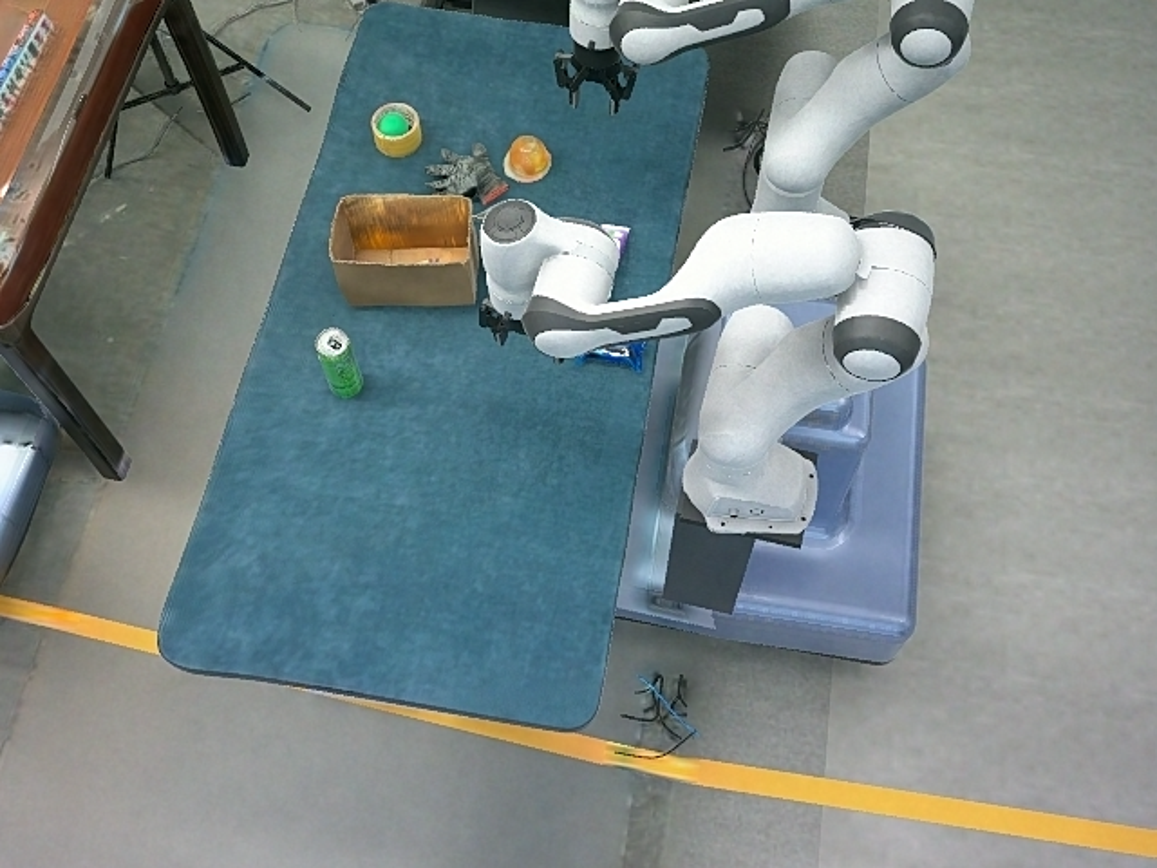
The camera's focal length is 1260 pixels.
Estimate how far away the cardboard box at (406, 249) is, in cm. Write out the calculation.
True size ~ 26.3 cm
Edge pixels: (329, 249), (479, 249)
Size in the image = 479 - 329 = 150 px
Depth = focal length * true size / size in the image = 1260 * 26.3 / 150 = 220.9 cm
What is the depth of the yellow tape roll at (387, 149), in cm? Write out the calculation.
True size ~ 10.8 cm
Edge pixels: (391, 103), (402, 157)
Size in the image = sqrt((402 - 391)**2 + (157 - 103)**2) = 55 px
Depth = focal length * true size / size in the image = 1260 * 10.8 / 55 = 247.4 cm
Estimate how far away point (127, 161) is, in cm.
337.8
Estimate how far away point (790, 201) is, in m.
2.134
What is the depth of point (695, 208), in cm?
329.4
